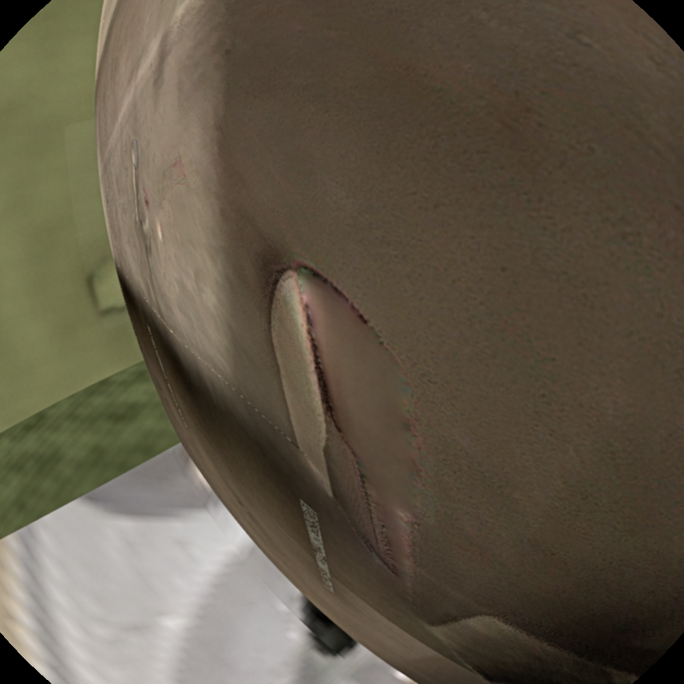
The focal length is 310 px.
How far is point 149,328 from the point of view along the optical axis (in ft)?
1.86

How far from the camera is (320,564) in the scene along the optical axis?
324mm

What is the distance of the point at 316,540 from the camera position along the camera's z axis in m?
0.28

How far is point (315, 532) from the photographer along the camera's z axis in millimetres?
263

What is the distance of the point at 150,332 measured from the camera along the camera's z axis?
57.2 cm

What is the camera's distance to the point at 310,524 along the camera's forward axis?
0.26 m

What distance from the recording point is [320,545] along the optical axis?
0.903 ft

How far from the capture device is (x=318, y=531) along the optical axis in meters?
0.25

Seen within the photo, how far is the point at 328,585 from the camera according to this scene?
368 millimetres
